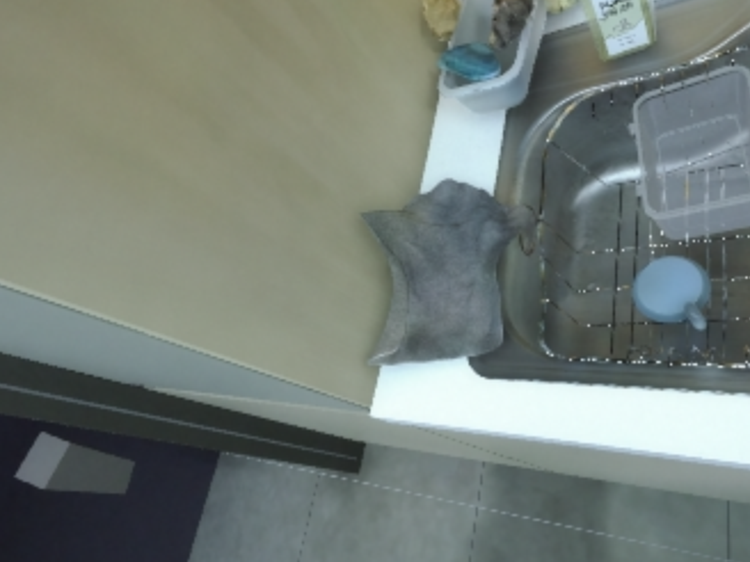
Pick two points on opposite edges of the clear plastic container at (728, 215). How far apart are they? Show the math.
Real size ≈ 18.8 cm
Opposite edges: (689, 78), (713, 232)
Size in pixels = √((713 − 689)² + (232 − 78)²) = 156 px
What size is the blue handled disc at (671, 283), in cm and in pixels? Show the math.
Real size ≈ 7.8 cm
Opposite edges: (667, 321), (675, 256)
Size in pixels = √((675 − 667)² + (321 − 256)²) = 65 px
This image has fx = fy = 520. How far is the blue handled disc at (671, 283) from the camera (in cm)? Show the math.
Distance from the camera = focal length × real size / size in pixels = 520 × 7.8 / 65 = 62.4 cm
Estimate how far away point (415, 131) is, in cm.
75.4
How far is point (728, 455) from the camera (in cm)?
43.9
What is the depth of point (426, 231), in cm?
64.9
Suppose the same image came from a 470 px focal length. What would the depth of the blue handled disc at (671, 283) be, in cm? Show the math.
Distance from the camera = focal length × real size / size in pixels = 470 × 7.8 / 65 = 56.4 cm
